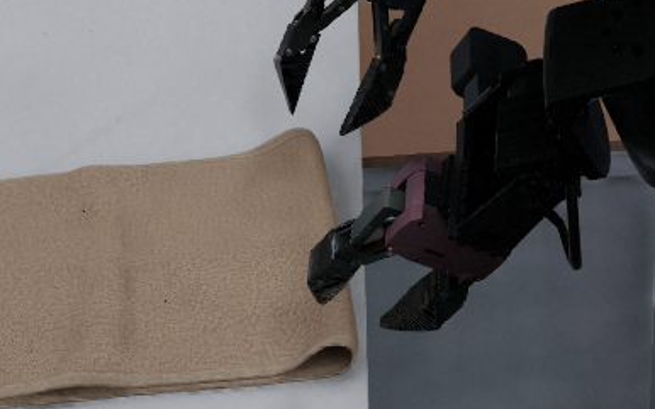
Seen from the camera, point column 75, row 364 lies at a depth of 1.30 m.
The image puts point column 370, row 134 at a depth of 2.22 m.
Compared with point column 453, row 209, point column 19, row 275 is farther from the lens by 0.28 m.
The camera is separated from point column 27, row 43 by 1.82 m.
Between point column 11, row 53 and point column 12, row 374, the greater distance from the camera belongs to point column 11, row 53.
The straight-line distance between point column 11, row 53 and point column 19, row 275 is 0.45 m.
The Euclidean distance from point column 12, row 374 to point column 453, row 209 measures 0.38 m.
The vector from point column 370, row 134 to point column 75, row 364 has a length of 0.98 m.
